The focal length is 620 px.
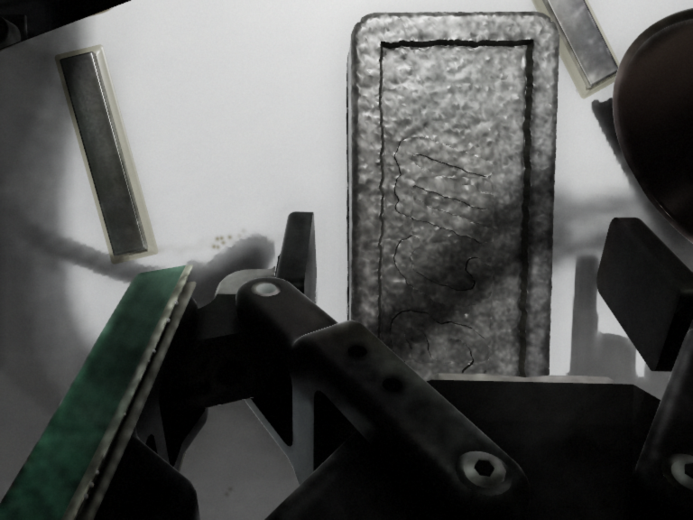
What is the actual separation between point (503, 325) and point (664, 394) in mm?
70

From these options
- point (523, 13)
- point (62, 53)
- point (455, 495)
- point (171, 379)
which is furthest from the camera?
point (62, 53)

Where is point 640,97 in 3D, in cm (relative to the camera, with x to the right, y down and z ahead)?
(8.1, -4.5, 17.2)

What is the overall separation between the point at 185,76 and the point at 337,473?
5.16 inches

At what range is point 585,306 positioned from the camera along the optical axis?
185 millimetres

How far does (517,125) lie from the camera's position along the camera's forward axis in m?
0.153

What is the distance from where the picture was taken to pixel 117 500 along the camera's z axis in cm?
7.4

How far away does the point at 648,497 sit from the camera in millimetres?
74

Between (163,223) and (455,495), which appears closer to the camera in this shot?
(455,495)

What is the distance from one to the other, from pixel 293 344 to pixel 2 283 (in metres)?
0.122

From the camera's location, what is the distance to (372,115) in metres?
0.150

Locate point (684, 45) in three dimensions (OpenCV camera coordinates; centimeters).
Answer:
(8.9, -5.6, 16.3)

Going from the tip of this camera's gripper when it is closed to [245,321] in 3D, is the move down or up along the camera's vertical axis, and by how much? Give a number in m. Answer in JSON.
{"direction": "down", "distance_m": 0.020}

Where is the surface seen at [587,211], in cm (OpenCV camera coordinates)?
(7.1, -1.4, 18.2)

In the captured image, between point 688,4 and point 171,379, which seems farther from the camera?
point 688,4

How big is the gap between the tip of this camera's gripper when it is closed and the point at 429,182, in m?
0.023

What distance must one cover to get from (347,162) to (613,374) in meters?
0.102

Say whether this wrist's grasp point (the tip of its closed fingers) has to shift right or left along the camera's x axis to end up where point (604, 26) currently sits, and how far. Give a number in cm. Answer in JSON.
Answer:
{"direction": "right", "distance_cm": 4.4}

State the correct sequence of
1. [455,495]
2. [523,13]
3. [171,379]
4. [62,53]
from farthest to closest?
[62,53] > [523,13] > [171,379] > [455,495]

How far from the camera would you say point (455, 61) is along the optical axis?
15.1cm

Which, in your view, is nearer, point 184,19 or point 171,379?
point 171,379

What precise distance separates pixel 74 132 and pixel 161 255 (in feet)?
0.139

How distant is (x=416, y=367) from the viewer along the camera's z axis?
159 mm

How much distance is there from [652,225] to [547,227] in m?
0.050

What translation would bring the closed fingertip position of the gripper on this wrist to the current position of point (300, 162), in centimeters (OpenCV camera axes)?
(-4.3, -2.0, 0.7)

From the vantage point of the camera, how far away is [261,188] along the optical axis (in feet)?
0.589

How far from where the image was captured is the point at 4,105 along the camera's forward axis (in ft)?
0.576
